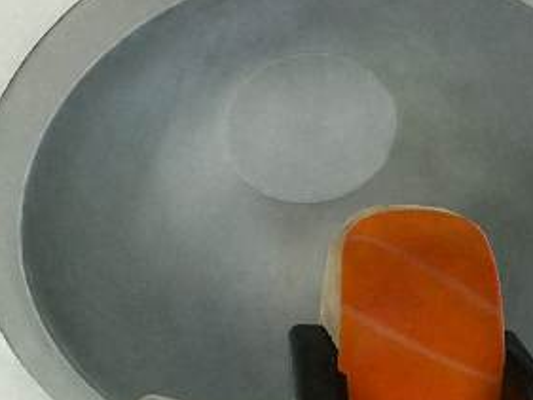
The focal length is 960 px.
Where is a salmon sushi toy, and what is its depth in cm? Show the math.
Position in the image: (406, 321)
Opposite edges: (337, 365), (504, 349)
Apparent size = sqrt((504 - 337)^2 + (365 - 349)^2) = 168 px
True size ≈ 2.7 cm
Distance = focal length * true size / apparent size = 960 * 2.7 / 168 = 15.4 cm
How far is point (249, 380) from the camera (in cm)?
28.1
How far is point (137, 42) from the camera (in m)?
0.233
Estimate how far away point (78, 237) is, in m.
0.257
